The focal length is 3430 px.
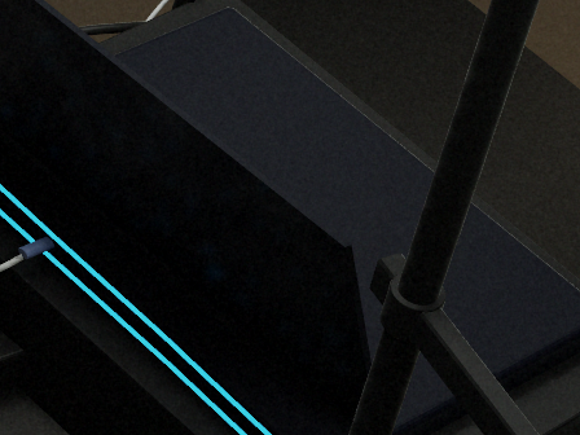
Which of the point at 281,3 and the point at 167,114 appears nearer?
the point at 167,114

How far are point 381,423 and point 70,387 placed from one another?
350 millimetres

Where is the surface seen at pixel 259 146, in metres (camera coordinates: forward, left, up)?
(2.526, 0.022, 0.052)

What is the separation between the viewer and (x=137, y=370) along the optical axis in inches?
93.07

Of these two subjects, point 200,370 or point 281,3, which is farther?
point 281,3

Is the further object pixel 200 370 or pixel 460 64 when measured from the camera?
pixel 460 64

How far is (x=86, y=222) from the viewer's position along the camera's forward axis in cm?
242.6

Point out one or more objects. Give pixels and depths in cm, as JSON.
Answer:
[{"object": "laptop", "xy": [289, 211], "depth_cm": 213.7}]

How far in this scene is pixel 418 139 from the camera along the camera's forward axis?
2.762m

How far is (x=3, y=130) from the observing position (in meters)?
2.465

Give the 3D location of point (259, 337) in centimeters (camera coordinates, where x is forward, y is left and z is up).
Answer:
(236.3, 2.1, -8.2)

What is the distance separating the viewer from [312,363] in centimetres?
231.7

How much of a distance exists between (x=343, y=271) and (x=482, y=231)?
38.9 centimetres

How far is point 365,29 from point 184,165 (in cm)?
65.3

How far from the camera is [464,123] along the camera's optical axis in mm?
1971

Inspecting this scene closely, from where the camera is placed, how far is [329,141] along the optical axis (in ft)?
8.360

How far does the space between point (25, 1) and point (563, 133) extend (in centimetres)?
70.4

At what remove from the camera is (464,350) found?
2046 mm
